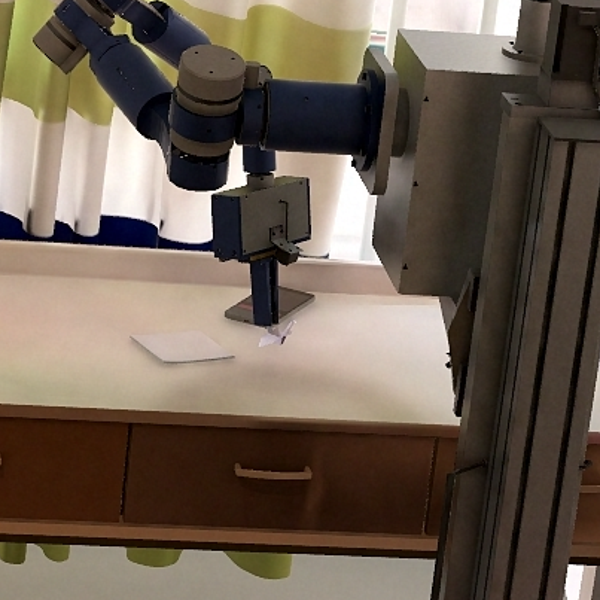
Find the depth of the desk drawer seen at (x=369, y=484). (Unit: m)
Answer:
Approximately 3.56 meters
is the spot at pixel (x=563, y=483) further away than 6 meters from cam
Answer:
No
how far is it the desk drawer seen at (x=369, y=484) to the spot at pixel (x=563, y=483)
(Unit: m)
Answer:
Approximately 0.52 meters
does the spot at pixel (x=148, y=121) sit closer to the lens than the spot at pixel (x=325, y=20) does
Answer:
Yes
Need to know if the spot at pixel (x=3, y=212) is further from the camera than the spot at pixel (x=407, y=60).
Answer:
Yes
Let me know the depth of the spot at pixel (x=317, y=508). (Unit: m)
Answer:
Approximately 3.56 meters
The spot at pixel (x=407, y=60) from the spot at pixel (x=325, y=20), distance, in m?
Answer:
Approximately 0.76 meters
Camera distance of the spot at pixel (x=139, y=29), in m?
Answer:
Approximately 3.49 meters
